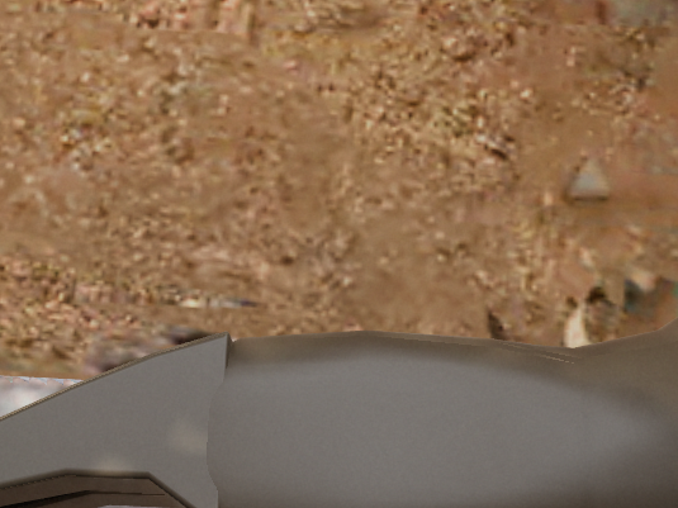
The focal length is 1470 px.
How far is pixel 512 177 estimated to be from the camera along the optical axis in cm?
68.8

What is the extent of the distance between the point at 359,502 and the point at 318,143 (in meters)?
0.565

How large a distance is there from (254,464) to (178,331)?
0.535m

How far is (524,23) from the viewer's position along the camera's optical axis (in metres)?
0.712

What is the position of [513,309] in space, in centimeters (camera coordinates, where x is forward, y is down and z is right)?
(66.6, 2.5, 8.0)

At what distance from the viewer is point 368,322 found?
0.665 m

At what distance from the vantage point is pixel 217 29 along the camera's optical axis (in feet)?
2.325

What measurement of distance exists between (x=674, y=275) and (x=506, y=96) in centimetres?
11.6

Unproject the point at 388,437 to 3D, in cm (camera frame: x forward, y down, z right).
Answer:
(13.3, 1.7, 0.5)

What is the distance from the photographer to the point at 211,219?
2.230ft

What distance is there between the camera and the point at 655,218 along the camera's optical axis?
68.2 centimetres

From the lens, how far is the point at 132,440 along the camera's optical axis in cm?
13.4

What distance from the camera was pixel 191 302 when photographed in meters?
0.668

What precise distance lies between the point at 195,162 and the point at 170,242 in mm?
41

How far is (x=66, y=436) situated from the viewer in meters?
0.134

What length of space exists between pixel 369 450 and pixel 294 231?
1.793ft

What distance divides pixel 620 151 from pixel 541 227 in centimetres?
5.6

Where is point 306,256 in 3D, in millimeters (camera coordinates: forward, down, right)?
(674, 1, -15)
